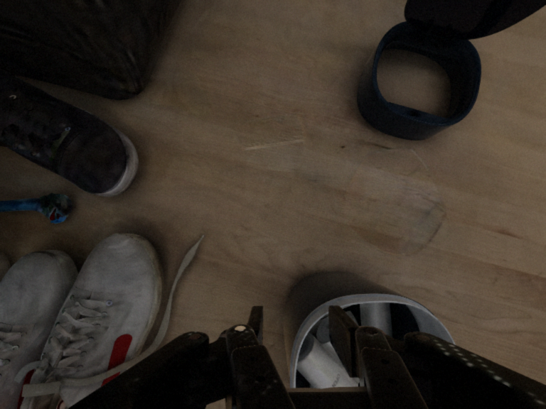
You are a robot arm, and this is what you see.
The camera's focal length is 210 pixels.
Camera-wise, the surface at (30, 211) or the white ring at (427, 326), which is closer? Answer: The white ring at (427, 326)
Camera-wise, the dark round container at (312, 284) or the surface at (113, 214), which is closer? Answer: The dark round container at (312, 284)
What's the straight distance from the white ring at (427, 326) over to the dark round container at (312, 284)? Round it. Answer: 4 inches
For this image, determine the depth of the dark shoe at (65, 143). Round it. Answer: 9 inches
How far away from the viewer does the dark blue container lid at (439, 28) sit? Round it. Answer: 10 inches
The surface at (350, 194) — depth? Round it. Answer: 11 inches
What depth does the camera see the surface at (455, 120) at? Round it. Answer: 10 inches
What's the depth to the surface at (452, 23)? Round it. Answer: 10 inches
